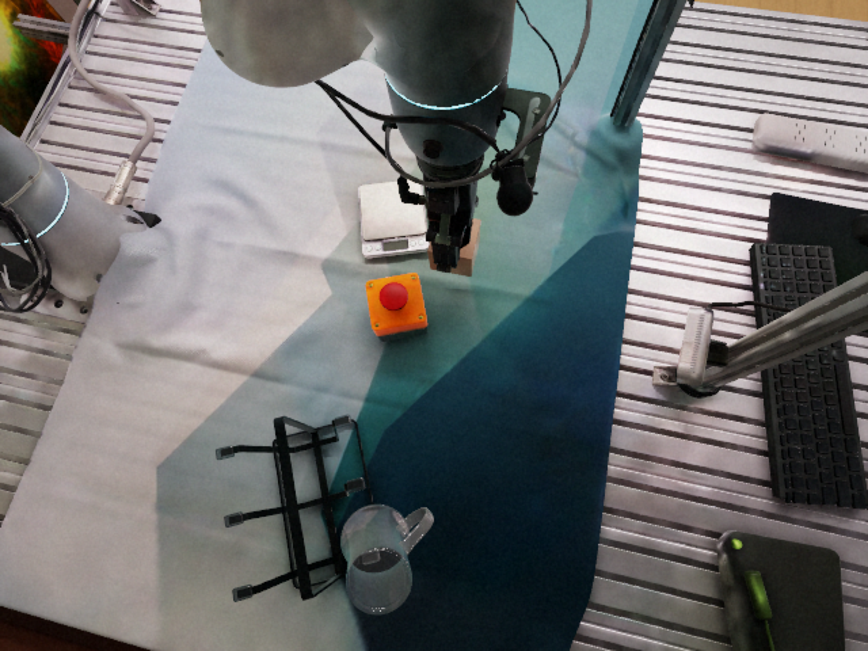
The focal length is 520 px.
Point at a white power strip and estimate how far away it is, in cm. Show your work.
Pixel: (844, 153)
Edge pixels: (808, 161), (815, 122)
Size in pixels = √((815 - 808)² + (161 - 122)²) = 40 px
Physical size ≈ 6.3 cm
Distance = focal length · physical size / size in pixels = 520 · 6.3 / 40 = 81.9 cm
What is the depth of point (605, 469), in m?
0.72
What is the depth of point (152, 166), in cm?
90.6
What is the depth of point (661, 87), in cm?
89.6
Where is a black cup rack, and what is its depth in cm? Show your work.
Pixel: (356, 486)
Edge pixels: (287, 416), (309, 599)
Size in pixels = √((309 - 287)² + (599 - 416)²) = 184 px
Physical size ≈ 20.2 cm
Distance = focal length · physical size / size in pixels = 520 · 20.2 / 184 = 57.1 cm
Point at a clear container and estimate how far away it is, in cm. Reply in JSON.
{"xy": [375, 563], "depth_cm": 55.9}
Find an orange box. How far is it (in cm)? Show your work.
Pixel: (387, 309)
Edge pixels: (390, 276), (402, 338)
Size in pixels = √((402 - 390)² + (338 - 276)²) = 63 px
Physical size ≈ 9.4 cm
Distance = focal length · physical size / size in pixels = 520 · 9.4 / 63 = 77.6 cm
